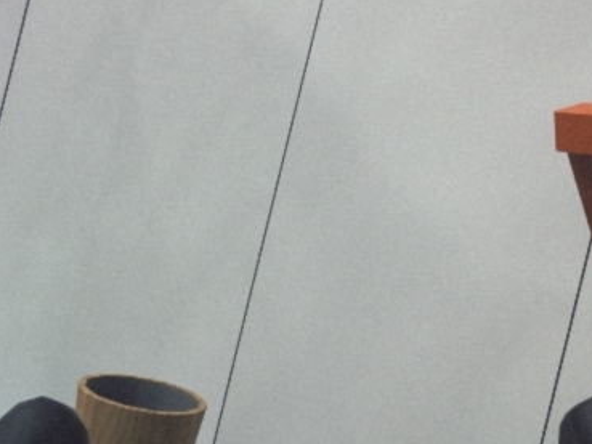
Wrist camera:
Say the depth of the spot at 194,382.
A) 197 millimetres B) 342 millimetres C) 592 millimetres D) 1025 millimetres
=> D
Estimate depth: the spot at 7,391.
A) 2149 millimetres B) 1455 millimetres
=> B
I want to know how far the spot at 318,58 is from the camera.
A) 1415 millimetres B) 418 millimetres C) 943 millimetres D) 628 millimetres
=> C
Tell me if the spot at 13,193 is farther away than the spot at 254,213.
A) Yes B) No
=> A
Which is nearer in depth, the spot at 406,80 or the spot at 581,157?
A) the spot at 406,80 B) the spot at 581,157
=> B
